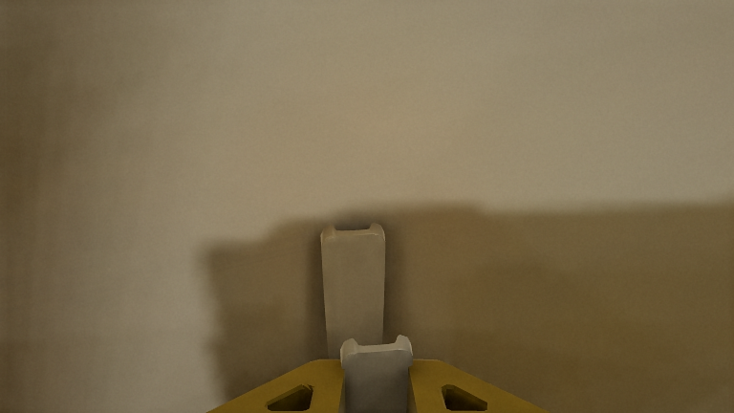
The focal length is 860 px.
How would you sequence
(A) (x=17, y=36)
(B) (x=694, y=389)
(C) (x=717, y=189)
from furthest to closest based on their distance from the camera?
(B) (x=694, y=389)
(C) (x=717, y=189)
(A) (x=17, y=36)

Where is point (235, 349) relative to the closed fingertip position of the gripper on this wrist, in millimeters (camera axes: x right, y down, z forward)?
(-23, -1, 24)

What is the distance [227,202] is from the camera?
0.122m

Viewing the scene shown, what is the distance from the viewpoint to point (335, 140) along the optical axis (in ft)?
0.379

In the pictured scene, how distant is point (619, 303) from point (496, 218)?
32mm

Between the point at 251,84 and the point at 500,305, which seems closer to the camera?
the point at 251,84

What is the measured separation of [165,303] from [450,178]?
5.0cm

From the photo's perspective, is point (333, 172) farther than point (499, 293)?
No

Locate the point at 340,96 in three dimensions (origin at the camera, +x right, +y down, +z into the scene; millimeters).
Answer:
(-3, -14, 111)

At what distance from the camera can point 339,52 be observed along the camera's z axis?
4.17 inches

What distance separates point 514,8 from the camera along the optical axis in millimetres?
103

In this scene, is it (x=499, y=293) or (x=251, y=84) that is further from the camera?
(x=499, y=293)

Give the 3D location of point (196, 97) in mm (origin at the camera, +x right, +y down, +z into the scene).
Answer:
(-22, -14, 109)

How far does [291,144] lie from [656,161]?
52mm

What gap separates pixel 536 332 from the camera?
14.9 centimetres

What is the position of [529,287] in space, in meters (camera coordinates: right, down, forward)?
(0.026, 0.013, 0.140)

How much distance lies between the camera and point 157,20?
3.97 inches

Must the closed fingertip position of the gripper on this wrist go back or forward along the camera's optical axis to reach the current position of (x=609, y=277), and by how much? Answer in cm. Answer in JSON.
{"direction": "forward", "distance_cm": 1.8}

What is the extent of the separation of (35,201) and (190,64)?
32mm

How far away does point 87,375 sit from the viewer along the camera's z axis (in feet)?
0.487

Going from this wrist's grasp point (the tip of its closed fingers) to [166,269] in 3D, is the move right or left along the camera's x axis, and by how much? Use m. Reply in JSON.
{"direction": "left", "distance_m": 0.032}

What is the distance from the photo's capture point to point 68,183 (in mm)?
118

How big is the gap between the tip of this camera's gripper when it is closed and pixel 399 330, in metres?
0.024

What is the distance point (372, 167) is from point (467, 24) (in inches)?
1.00

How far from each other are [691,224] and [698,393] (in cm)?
5.0

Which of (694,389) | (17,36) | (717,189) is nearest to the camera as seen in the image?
(17,36)

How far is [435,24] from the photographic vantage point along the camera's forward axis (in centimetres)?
10.4
